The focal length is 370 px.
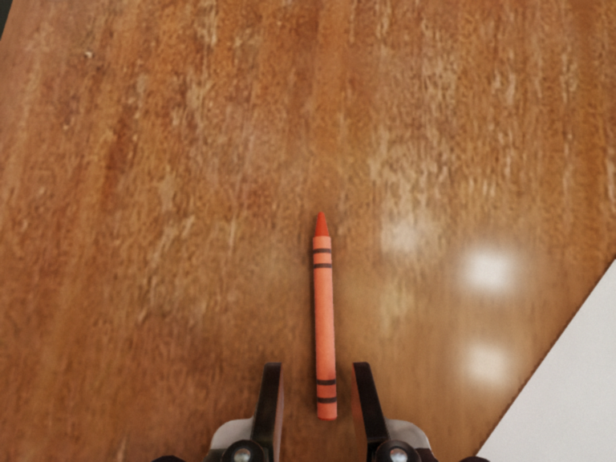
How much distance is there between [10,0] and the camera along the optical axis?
1.151 m

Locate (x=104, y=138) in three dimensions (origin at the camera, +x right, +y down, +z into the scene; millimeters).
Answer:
(-101, -46, 183)

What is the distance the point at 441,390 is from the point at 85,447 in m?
0.151

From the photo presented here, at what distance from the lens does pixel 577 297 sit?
163 millimetres

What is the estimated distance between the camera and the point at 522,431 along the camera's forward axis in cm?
15.0

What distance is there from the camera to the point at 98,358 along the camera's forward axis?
160mm

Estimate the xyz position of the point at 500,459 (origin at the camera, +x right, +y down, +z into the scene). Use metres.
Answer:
(0.077, 0.092, 0.148)

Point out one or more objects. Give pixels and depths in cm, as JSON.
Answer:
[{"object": "crayon", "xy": [320, 267], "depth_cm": 15.9}]

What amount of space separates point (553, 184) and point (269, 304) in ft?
0.477

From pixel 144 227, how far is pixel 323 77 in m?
0.116

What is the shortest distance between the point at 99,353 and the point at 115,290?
0.090 ft

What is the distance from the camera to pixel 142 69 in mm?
191

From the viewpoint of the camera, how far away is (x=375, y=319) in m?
0.162

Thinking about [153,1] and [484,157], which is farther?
[153,1]

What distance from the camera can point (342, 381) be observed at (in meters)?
0.157

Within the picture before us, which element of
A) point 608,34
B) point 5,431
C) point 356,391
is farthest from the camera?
point 608,34

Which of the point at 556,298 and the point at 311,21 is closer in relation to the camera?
the point at 556,298

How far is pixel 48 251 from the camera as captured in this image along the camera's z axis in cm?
17.1
